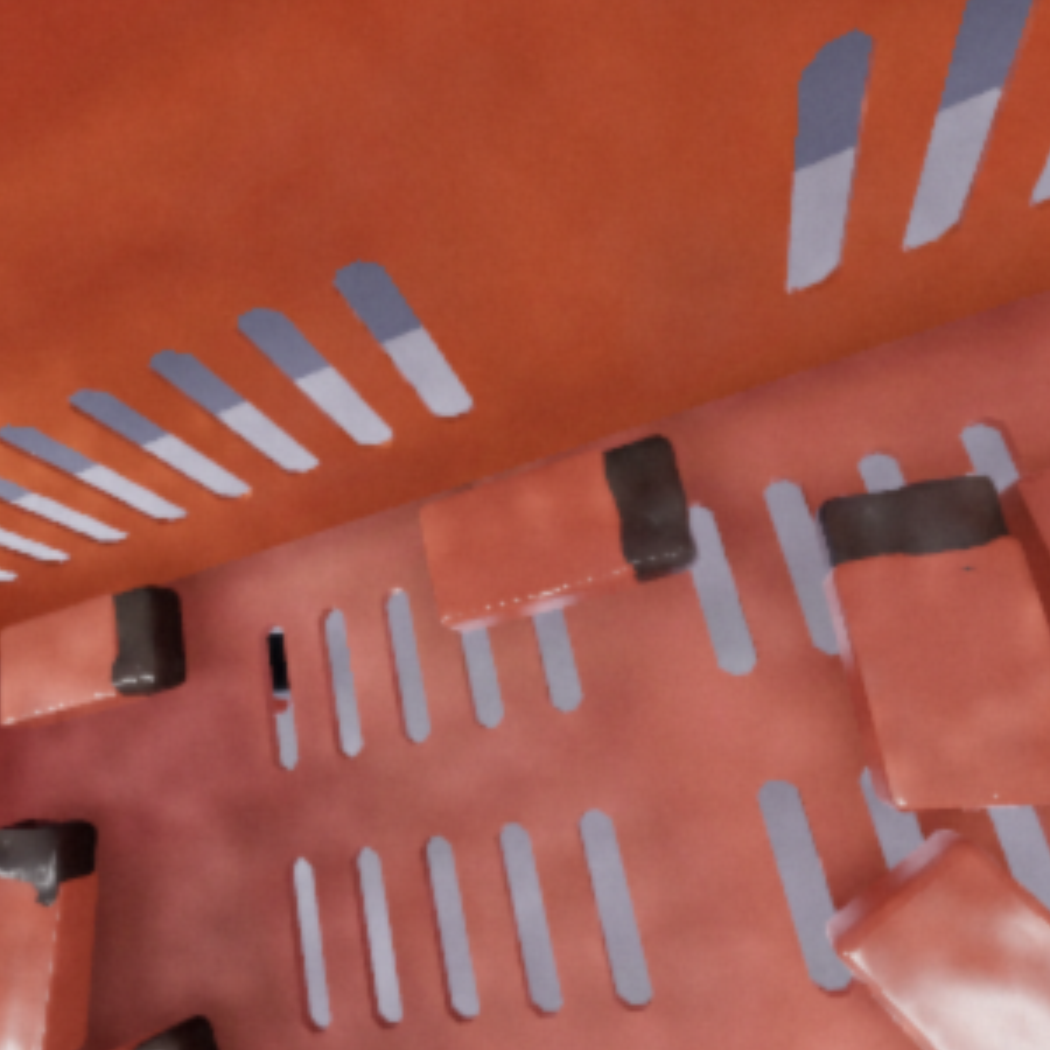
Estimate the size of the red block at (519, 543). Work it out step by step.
Physical size ≈ 4.2 cm
Opposite edges: (430, 567), (686, 500)
Apparent size = √((686 − 430)² + (567 − 500)²) = 265 px
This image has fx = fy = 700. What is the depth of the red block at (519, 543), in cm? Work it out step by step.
Depth = focal length × physical size / apparent size = 700 × 4.2 / 265 = 11.1 cm
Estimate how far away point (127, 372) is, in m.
0.094
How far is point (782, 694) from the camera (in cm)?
10.6
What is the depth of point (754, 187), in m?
0.080
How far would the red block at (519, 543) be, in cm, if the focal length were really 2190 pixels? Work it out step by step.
Depth = focal length × physical size / apparent size = 2190 × 4.2 / 265 = 34.7 cm
